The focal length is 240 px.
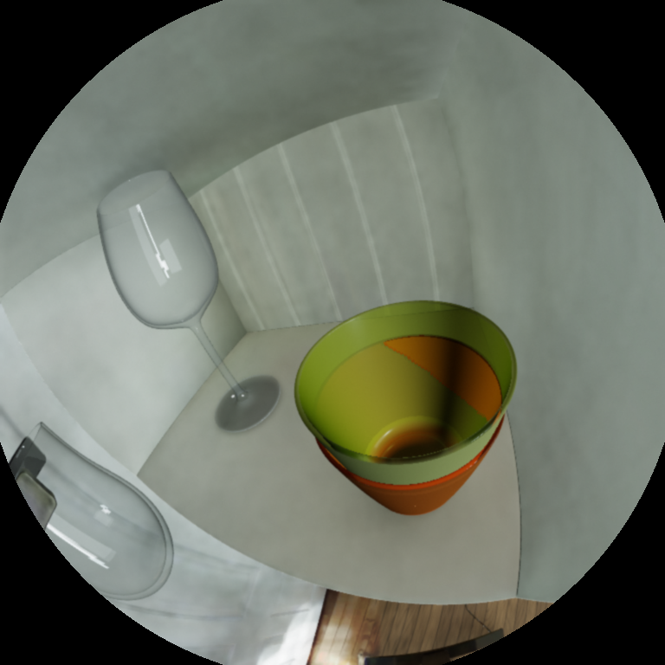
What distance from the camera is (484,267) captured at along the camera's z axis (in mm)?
180

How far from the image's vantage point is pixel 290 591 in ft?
1.770

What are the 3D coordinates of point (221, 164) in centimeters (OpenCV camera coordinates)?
(-12.2, -18.3, 20.0)

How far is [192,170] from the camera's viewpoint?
17.2 cm

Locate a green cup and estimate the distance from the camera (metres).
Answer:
[351,388], 0.116 metres

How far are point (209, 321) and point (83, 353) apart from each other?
190 millimetres

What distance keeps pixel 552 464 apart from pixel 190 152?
0.298 meters

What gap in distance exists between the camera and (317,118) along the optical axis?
0.160 metres

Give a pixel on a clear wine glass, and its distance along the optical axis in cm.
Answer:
(177, 256), 13.3 cm

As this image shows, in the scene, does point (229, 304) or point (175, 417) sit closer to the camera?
point (175, 417)

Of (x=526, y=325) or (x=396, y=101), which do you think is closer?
(x=526, y=325)

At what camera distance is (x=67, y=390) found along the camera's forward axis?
126 millimetres

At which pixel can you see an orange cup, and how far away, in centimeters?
(439, 493), 6.3 centimeters

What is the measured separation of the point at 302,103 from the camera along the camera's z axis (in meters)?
0.121

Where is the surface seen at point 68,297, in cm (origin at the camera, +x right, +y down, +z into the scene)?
(-26.1, -3.5, 13.3)

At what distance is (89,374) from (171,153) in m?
0.219

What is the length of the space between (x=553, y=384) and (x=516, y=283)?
6.6cm

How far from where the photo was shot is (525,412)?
104 millimetres

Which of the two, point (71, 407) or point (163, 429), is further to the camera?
point (163, 429)

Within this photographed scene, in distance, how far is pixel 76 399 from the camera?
0.133 m
